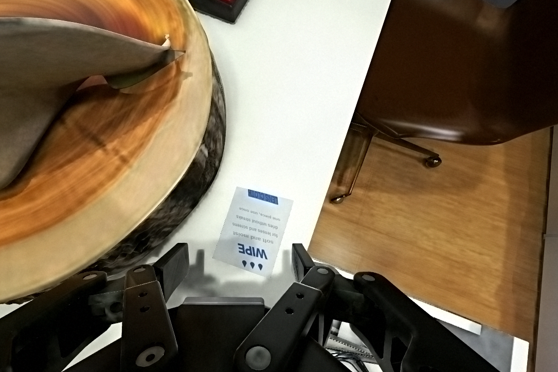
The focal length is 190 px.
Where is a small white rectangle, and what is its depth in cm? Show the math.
Position in the image: (258, 226)
Edges: (241, 268), (264, 193)
Size in pixels = √((264 - 241)² + (268 - 193)²) = 78 px
Physical size ≈ 7.6 cm
Distance = focal length × physical size / size in pixels = 190 × 7.6 / 78 = 18.5 cm
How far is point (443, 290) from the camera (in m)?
0.872
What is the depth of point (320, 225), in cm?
93.5
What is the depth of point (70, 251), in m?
0.126
